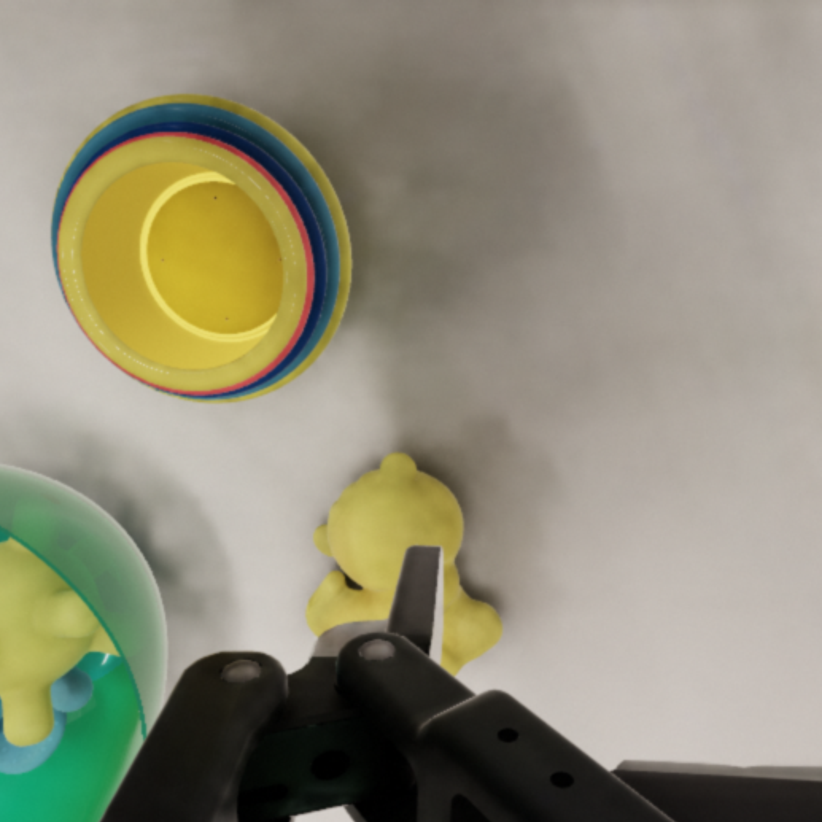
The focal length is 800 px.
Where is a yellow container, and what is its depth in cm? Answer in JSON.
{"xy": [140, 328], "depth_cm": 23.1}
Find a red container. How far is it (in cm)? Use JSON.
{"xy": [180, 134], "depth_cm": 20.3}
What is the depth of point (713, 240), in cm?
26.7
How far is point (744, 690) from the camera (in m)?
0.32
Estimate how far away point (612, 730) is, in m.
0.33
